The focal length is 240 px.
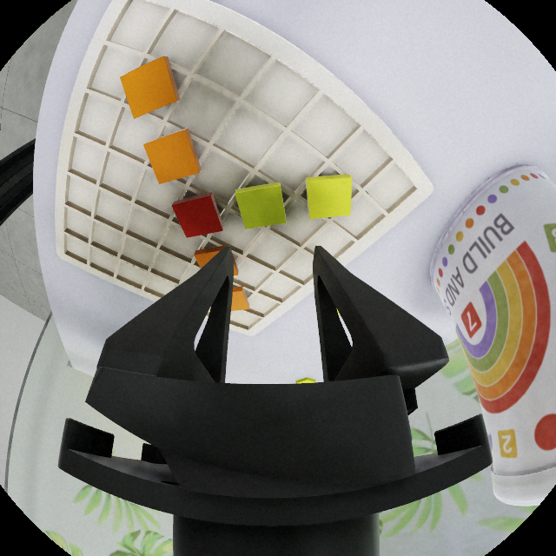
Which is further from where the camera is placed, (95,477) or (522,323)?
(522,323)

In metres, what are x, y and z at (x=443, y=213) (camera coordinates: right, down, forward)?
(0.128, -0.050, 0.149)

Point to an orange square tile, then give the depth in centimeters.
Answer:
[155, 83], 7.6 centimeters

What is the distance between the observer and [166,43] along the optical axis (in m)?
0.066

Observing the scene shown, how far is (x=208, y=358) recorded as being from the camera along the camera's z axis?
0.311 ft

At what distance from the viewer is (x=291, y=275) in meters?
0.191

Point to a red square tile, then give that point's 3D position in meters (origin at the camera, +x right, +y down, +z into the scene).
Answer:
(200, 221), at (-0.048, -0.034, 0.139)

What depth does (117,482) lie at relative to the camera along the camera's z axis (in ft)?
0.084

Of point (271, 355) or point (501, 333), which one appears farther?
point (271, 355)

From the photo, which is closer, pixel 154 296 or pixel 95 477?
pixel 95 477

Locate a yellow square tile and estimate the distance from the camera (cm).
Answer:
[338,195], 12.8 cm

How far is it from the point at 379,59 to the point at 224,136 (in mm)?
94

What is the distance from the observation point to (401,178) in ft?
0.422

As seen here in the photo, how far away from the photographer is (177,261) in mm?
176

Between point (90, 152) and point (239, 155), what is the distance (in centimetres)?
9.8

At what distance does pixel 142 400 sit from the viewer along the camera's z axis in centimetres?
3.9

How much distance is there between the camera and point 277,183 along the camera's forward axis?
12.6cm

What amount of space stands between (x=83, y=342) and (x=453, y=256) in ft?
1.658

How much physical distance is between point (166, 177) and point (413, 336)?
13.4 centimetres

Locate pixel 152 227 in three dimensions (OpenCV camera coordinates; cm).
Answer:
(-8.9, -3.6, 15.0)
